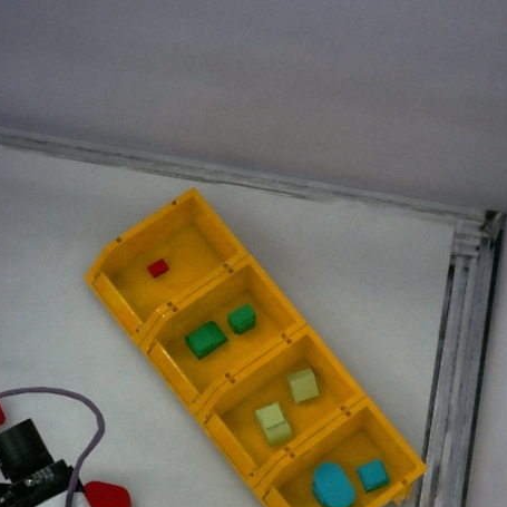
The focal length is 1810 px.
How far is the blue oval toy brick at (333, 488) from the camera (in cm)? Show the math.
Actual size ≈ 4.8 cm
Opposite edges: (316, 499), (348, 479)
Apparent size = √((348 - 316)² + (499 - 479)²) = 38 px
Depth = focal length × actual size / apparent size = 1810 × 4.8 / 38 = 228.6 cm
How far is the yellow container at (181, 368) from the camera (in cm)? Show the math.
Actual size ≈ 18.8 cm
Opposite edges: (162, 378), (276, 285)
Apparent size = √((276 - 162)² + (378 - 285)²) = 147 px
Depth = focal length × actual size / apparent size = 1810 × 18.8 / 147 = 231.5 cm
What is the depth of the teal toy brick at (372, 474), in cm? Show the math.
Actual size ≈ 3.6 cm
Opposite edges: (367, 463), (379, 489)
Apparent size = √((379 - 367)² + (489 - 463)²) = 29 px
Depth = focal length × actual size / apparent size = 1810 × 3.6 / 29 = 224.7 cm
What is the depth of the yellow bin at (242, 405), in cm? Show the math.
Actual size ≈ 18.8 cm
Opposite edges: (220, 451), (335, 356)
Apparent size = √((335 - 220)² + (451 - 356)²) = 149 px
Depth = focal length × actual size / apparent size = 1810 × 18.8 / 149 = 228.4 cm
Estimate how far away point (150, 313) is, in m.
2.376
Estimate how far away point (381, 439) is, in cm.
229.3
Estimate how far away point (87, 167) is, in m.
2.456
